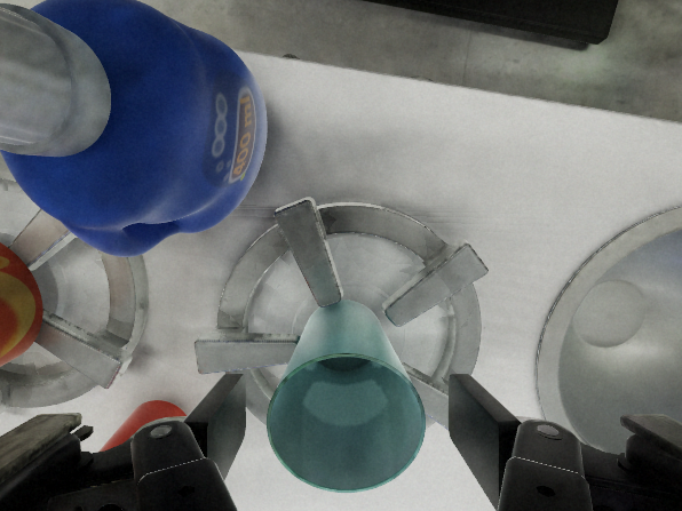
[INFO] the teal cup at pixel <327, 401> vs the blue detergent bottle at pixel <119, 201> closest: the blue detergent bottle
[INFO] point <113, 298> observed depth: 18 cm
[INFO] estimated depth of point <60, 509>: 7 cm
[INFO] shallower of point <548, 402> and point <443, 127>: point <443, 127>
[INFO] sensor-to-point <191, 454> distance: 7 cm
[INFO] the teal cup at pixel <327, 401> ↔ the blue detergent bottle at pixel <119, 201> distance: 11 cm
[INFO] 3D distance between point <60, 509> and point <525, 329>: 20 cm
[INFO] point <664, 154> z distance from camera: 18 cm
